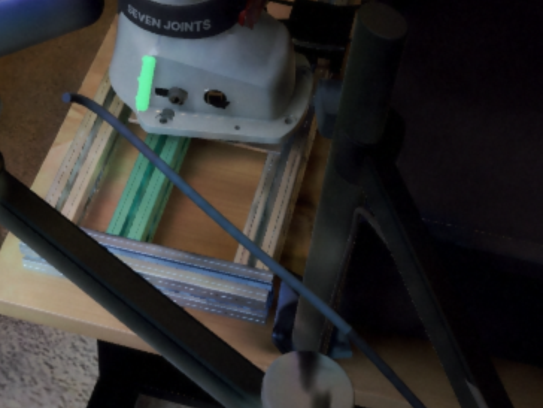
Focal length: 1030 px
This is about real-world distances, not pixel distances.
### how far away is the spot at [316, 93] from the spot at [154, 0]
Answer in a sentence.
They're about 29.7 centimetres apart.

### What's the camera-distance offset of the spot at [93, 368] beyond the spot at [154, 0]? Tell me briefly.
76.3 centimetres behind.

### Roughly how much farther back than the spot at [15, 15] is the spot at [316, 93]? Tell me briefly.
About 23.4 centimetres.

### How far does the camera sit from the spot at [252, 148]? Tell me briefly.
Roughly 110.6 centimetres from the viewpoint.

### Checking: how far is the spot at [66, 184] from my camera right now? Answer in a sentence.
It's 105.5 centimetres away.

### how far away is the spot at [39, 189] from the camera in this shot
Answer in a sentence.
The camera is 109.2 centimetres from the spot at [39, 189].

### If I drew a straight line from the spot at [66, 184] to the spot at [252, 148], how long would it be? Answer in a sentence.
It comes to 20.2 centimetres.

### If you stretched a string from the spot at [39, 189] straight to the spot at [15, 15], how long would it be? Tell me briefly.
Just about 56.9 centimetres.

